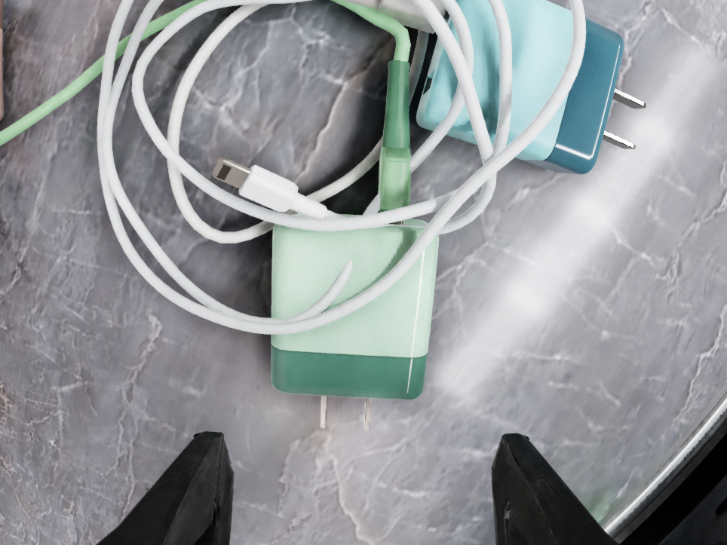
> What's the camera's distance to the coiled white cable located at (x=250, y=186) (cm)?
10.5 cm
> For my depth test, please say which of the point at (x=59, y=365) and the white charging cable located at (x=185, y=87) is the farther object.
the point at (x=59, y=365)
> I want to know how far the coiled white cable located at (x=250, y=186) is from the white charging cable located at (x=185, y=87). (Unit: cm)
3.3 cm
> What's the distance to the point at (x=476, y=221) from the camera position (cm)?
14.2 cm
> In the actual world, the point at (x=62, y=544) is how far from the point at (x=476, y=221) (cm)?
21.8 cm
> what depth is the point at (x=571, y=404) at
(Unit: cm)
15.6 cm
